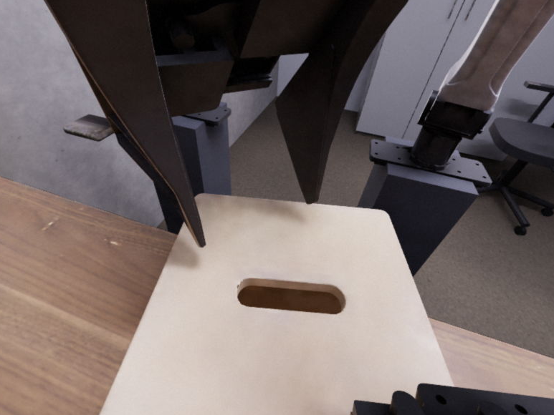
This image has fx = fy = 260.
Q1. How far away from the viewer does the point at [411, 378] sit? Round it.
A1. 12 cm

Q2. Of the point at [430, 370] and the point at [407, 185], is the latter farther from the camera? Reply YES or NO.
A2. YES

Q3. Tell me: the point at [19, 335] or the point at [140, 142], which is nearer the camera?
A3. the point at [140, 142]

Q4. Say whether the point at [227, 12] sits closer to the lens than the point at [493, 358] does. Reply YES or NO.
A4. YES

